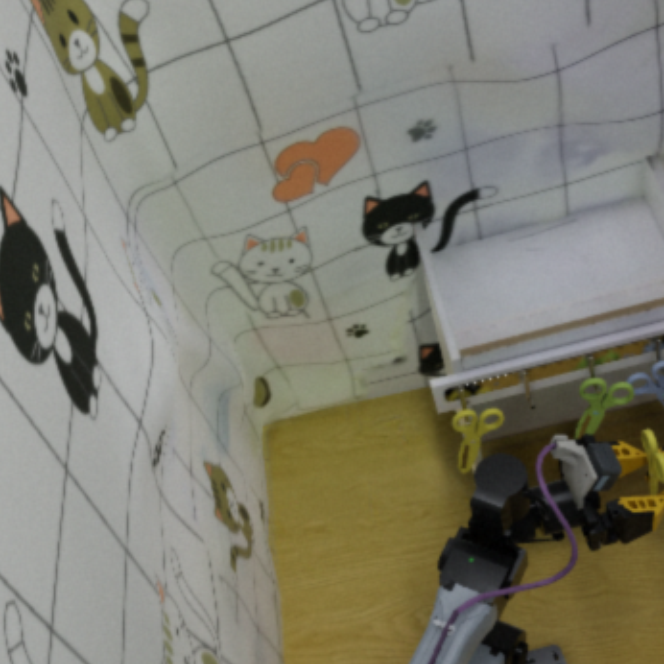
Prompt: How far from the camera would you say the spot at pixel x=624, y=325 is? Use a full sentence.
Response: The spot at pixel x=624, y=325 appears at a camera distance of 128cm.

Prompt: Find the distance between the spot at pixel x=526, y=490 and the green scissors at x=601, y=405. Use a full sentence.
Response: Taking depth into account, the spot at pixel x=526, y=490 and the green scissors at x=601, y=405 are 22cm apart.

Prompt: camera to the green scissors at x=601, y=405 distance pls
Tell me briefly.
Response: The green scissors at x=601, y=405 are at a depth of 134cm.

